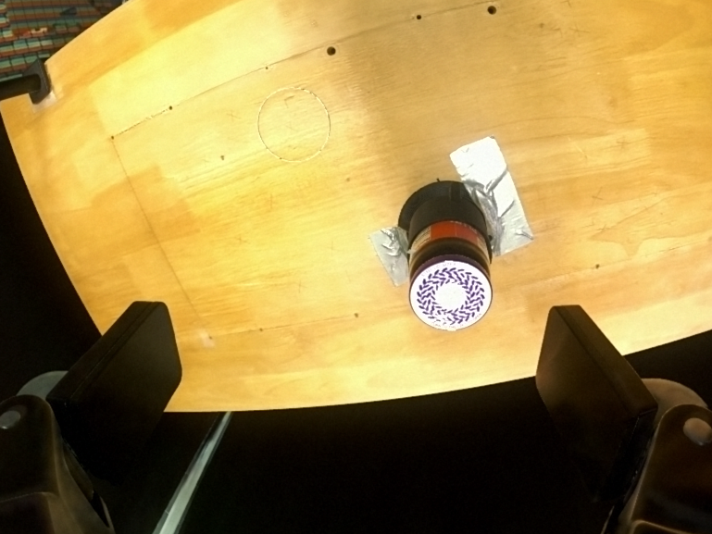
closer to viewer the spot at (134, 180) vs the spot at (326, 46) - The spot at (326, 46).
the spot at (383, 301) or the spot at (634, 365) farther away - The spot at (634, 365).
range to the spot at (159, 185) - 0.480 meters.
